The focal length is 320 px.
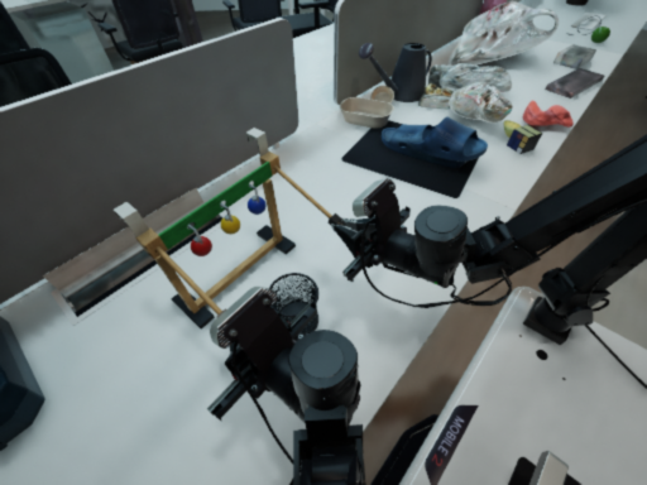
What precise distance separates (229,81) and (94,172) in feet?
1.226

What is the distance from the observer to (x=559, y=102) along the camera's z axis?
3.923ft

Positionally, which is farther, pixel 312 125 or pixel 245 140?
pixel 312 125

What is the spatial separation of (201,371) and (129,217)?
1.002ft

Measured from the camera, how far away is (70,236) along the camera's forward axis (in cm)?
68.1

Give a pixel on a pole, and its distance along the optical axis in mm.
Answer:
[331, 220], 540 mm

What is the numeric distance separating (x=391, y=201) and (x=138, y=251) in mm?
636

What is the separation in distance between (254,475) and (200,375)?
0.186 meters

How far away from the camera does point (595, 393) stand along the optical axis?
52.7 centimetres

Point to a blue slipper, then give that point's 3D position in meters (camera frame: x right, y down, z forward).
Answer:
[455,138], at (0.366, -0.289, 0.872)

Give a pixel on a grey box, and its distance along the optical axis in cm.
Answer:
(571,61), 138.8 cm

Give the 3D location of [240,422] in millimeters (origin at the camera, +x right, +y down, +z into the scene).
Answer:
(-135, 293, 513)

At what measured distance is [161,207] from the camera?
0.777 meters

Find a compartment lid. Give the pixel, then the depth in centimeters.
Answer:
[110, 253], 73.0 centimeters

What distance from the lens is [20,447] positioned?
497 millimetres

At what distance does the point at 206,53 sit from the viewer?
0.706 metres

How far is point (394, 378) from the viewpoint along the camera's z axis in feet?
1.815

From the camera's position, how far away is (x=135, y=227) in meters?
0.439

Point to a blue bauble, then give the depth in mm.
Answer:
(258, 203), 565 mm

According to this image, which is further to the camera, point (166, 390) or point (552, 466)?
point (166, 390)

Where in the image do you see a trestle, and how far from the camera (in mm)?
[273,241], 735 mm

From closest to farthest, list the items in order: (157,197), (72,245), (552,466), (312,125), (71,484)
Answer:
1. (552,466)
2. (71,484)
3. (72,245)
4. (157,197)
5. (312,125)

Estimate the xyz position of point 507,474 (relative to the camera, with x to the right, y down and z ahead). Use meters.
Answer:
(0.268, 0.338, 0.459)
